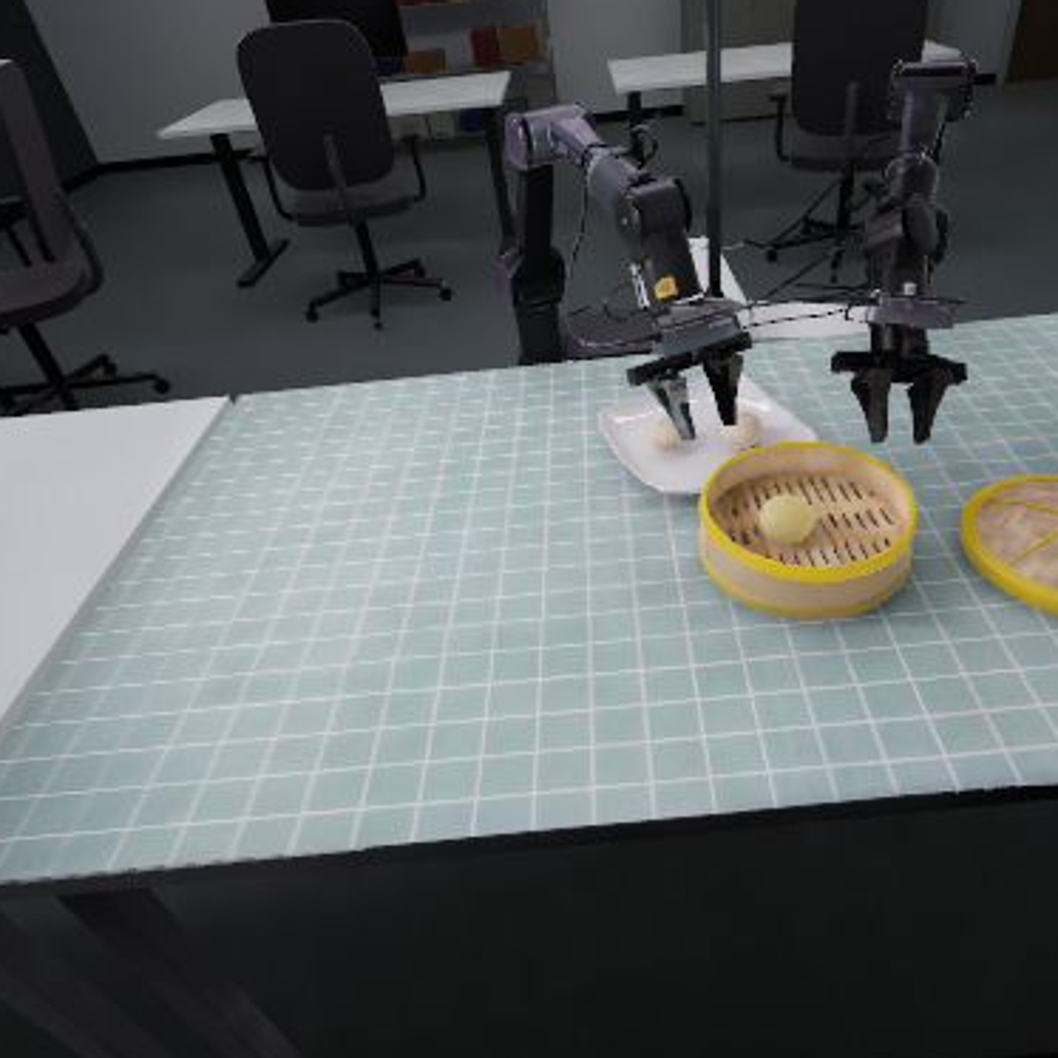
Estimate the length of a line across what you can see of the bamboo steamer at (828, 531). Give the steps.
Real span: about 20.6 cm
Endpoints: (701, 531), (916, 531)
Span in pixels = 916 - 701 = 215 px
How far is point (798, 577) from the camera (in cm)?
72.0
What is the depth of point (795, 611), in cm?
74.6
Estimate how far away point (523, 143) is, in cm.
90.6
